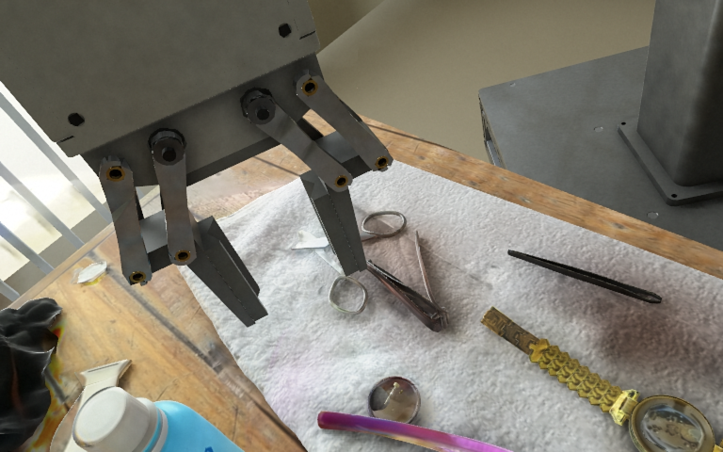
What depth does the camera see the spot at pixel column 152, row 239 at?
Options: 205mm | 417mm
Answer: 205mm
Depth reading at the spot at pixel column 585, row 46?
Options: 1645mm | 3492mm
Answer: 1645mm
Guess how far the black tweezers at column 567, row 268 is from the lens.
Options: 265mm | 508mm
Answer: 265mm
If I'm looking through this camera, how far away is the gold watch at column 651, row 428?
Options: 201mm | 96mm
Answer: 201mm
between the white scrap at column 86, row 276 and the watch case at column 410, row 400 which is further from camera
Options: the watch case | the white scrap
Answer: the white scrap
